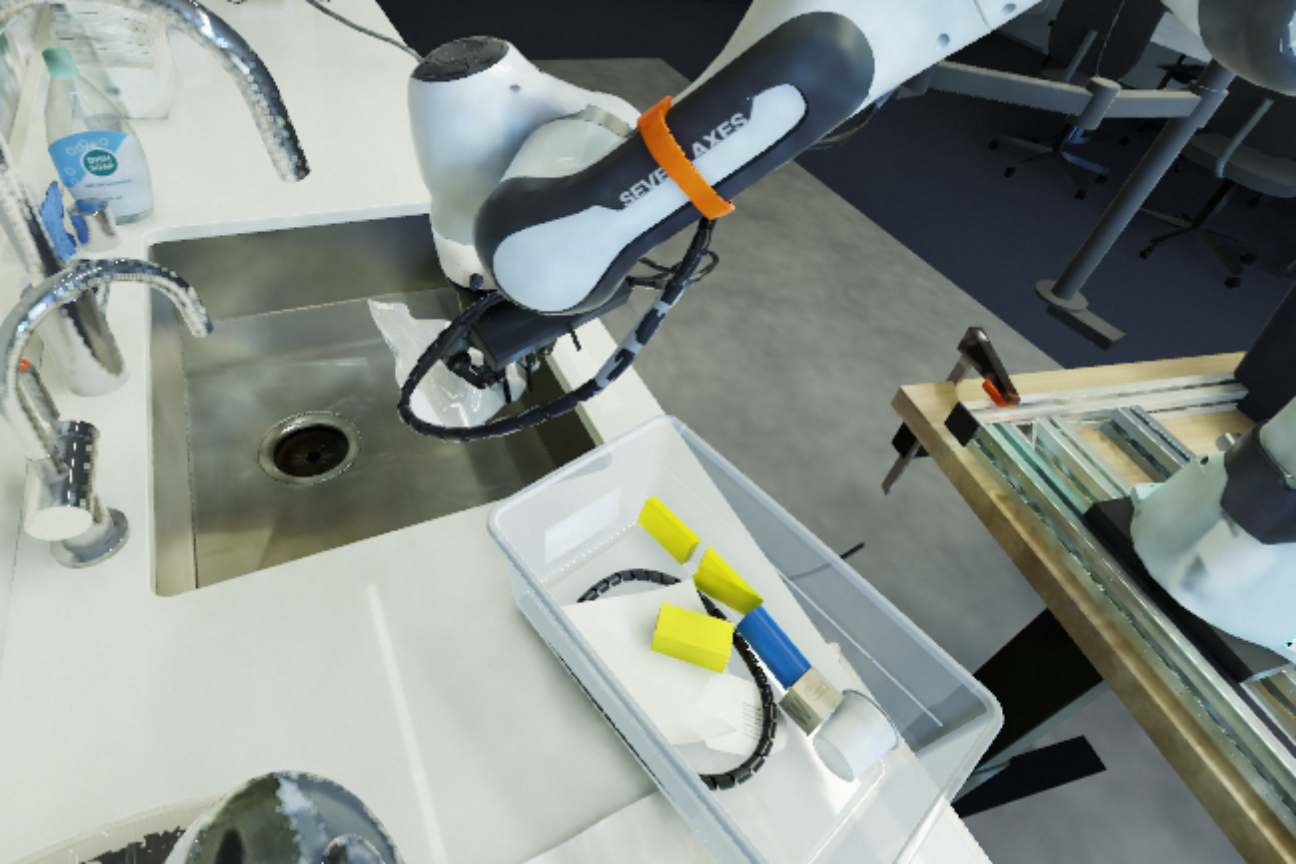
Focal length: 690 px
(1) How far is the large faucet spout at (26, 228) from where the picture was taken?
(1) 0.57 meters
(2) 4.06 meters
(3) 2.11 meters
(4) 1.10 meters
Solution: (1) 0.57 meters
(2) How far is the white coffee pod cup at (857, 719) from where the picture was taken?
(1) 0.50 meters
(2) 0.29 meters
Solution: (1) 0.50 meters
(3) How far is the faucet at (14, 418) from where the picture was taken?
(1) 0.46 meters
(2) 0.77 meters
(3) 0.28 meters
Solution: (1) 0.46 meters
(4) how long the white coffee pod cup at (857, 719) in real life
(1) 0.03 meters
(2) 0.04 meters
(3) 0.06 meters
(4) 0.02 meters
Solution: (3) 0.06 meters
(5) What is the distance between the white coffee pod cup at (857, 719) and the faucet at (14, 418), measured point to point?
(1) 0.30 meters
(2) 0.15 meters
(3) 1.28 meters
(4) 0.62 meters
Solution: (4) 0.62 meters
